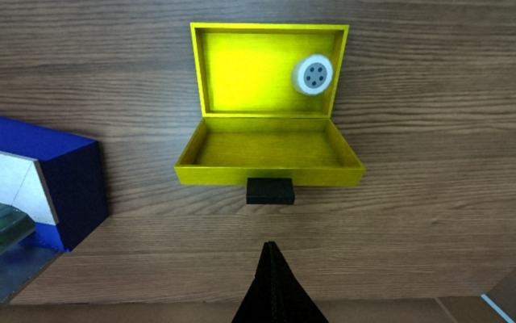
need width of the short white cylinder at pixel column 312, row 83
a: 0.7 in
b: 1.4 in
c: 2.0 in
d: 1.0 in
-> b
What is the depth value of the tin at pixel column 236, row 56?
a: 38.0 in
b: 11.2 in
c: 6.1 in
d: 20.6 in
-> c
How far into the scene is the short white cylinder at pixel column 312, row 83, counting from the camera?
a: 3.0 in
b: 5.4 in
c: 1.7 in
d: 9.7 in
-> b
